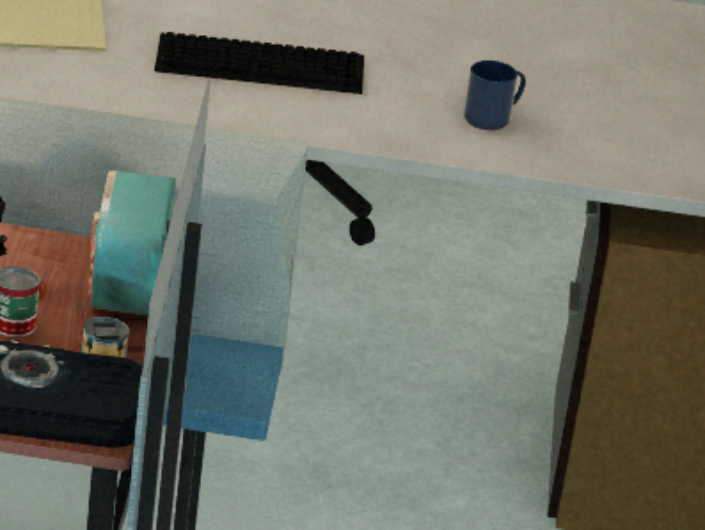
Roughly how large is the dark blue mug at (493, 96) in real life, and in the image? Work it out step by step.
Physical span ≈ 11.9 cm
Endpoints: (489, 129), (499, 62)
Apparent span = √((499 − 489)² + (129 − 62)²) = 68 px
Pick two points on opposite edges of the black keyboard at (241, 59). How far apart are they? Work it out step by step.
Physical span ≈ 35.7 cm
Endpoints: (158, 51), (363, 73)
Apparent span = √((363 − 158)² + (73 − 51)²) = 206 px
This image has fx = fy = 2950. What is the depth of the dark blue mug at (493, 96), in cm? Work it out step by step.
Distance from the camera = focal length × physical span / apparent span = 2950 × 11.9 / 68 = 516.2 cm
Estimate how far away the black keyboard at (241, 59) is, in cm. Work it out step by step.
Distance from the camera = focal length × physical span / apparent span = 2950 × 35.7 / 206 = 511.2 cm
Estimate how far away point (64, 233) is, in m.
4.661
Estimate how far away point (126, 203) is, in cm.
444.8
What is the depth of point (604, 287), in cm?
499.5
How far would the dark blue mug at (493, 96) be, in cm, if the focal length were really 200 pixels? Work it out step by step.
Distance from the camera = focal length × physical span / apparent span = 200 × 11.9 / 68 = 35.0 cm
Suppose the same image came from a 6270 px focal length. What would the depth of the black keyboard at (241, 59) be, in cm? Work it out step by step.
Distance from the camera = focal length × physical span / apparent span = 6270 × 35.7 / 206 = 1086.6 cm
